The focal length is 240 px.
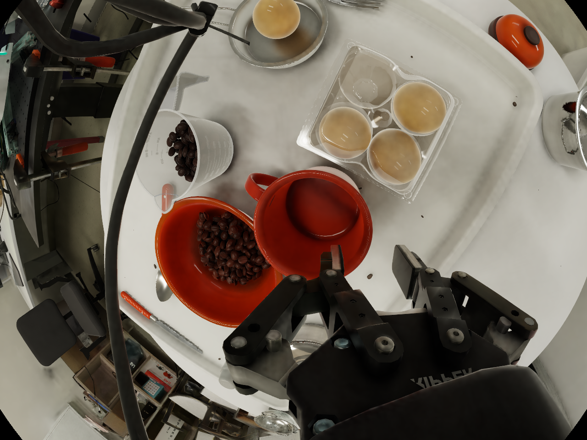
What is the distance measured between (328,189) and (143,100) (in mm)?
275

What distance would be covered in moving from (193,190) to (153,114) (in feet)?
0.683

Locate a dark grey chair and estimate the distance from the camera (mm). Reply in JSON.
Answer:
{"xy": [93, 322], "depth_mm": 1122}

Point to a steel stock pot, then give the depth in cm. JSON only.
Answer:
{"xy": [552, 135], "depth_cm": 14.3}

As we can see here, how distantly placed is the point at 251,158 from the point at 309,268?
0.134 m

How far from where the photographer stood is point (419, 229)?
0.234 meters

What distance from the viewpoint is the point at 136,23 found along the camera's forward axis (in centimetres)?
82.8

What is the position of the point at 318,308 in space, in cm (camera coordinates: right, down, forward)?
(1.3, 4.6, 11.8)

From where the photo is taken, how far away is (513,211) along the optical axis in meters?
0.202

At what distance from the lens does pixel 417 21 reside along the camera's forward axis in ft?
0.537

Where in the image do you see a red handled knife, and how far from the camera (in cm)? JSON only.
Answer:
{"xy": [147, 314], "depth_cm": 39.1}

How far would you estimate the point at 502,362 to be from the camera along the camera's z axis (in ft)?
0.169

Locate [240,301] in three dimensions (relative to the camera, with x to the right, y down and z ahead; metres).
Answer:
(-0.068, 0.104, 0.289)

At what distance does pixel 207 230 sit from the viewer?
0.922ft

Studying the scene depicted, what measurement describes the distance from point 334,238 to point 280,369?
193 millimetres

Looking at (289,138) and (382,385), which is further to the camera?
(289,138)

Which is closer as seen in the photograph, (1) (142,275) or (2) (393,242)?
(2) (393,242)

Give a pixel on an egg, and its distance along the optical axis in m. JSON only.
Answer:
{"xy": [269, 24], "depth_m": 0.154}

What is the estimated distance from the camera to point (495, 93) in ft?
0.543

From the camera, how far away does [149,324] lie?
39.3cm

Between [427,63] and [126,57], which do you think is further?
[126,57]
